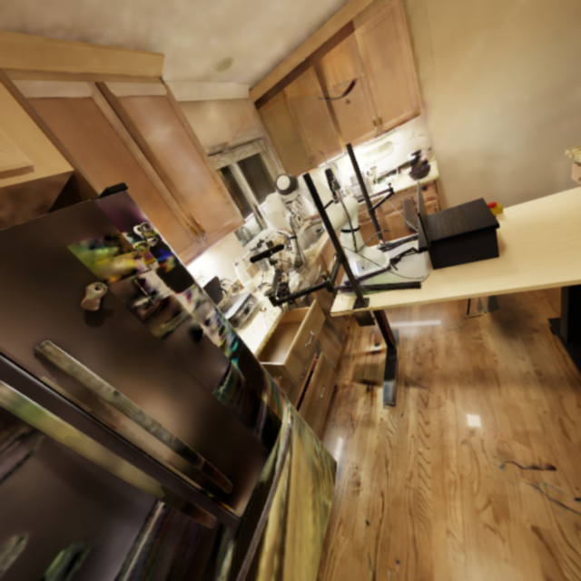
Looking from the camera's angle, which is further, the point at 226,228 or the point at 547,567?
the point at 226,228

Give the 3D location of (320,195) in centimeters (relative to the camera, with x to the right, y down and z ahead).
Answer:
(15.4, -48.1, 118.5)

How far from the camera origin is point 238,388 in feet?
2.857

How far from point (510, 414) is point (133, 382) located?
176.0 centimetres

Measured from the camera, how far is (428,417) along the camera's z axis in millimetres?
1416

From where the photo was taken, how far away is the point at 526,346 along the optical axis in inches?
58.26

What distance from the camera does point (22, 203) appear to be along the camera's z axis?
0.771m

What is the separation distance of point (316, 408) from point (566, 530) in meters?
1.095

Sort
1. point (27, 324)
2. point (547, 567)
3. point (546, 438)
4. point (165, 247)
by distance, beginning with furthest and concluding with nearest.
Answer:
point (546, 438) → point (547, 567) → point (165, 247) → point (27, 324)

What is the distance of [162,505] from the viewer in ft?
2.066

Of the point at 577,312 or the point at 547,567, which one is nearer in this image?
the point at 547,567

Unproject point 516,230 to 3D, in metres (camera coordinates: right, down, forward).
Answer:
(1.020, -0.272, 1.054)

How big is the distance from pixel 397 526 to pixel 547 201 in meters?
1.698

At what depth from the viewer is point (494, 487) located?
1067 mm

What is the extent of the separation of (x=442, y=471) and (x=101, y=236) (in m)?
1.750

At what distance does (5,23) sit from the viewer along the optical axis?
838 mm

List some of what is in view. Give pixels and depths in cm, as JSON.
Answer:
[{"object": "black box", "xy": [445, 223], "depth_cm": 108.4}, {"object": "cabinet door", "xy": [159, 126], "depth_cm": 129.3}, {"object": "fridge", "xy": [212, 420], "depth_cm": 77.4}]

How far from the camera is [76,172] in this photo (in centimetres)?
74.7
